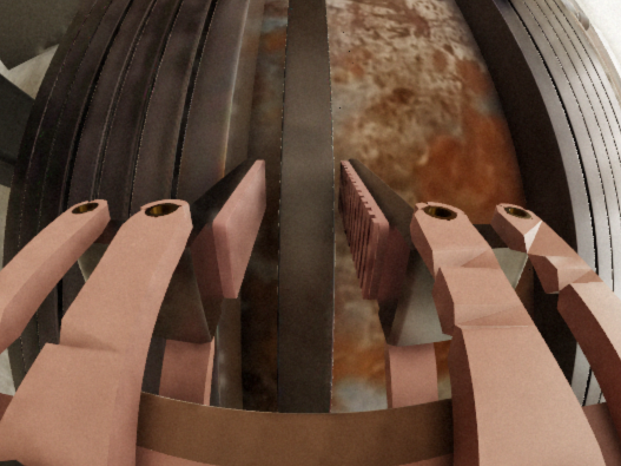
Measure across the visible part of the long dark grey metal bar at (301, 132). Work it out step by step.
True span ≈ 1.8 cm
Opposite edges: (281, 132), (332, 132)
Apparent span = 332 - 281 = 51 px
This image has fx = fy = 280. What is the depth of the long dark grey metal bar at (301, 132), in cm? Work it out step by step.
Depth = focal length * true span / apparent span = 280 * 1.8 / 51 = 9.9 cm
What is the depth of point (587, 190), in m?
0.10
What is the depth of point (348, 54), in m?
0.15
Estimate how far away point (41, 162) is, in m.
0.10
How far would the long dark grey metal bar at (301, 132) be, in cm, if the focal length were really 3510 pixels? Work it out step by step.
Depth = focal length * true span / apparent span = 3510 * 1.8 / 51 = 123.9 cm
